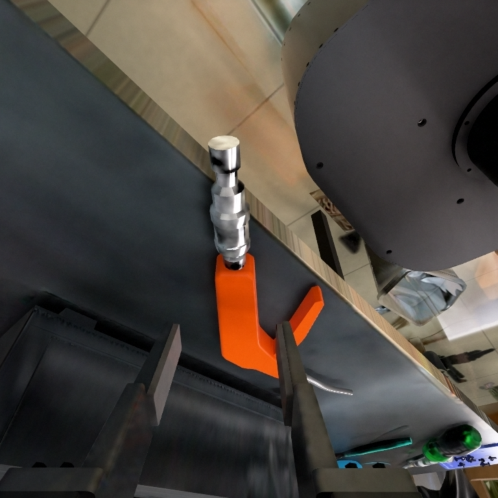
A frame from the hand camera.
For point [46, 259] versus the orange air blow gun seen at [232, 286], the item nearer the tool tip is the orange air blow gun seen at [232, 286].
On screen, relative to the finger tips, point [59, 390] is lower.
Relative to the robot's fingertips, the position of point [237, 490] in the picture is lower.
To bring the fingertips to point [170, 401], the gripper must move 5.3 cm left, 10.4 cm down and 5.0 cm forward.
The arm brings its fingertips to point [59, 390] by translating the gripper 11.1 cm left, 5.0 cm down and 1.1 cm forward.
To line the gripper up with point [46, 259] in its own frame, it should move 11.7 cm left and 3.0 cm up.
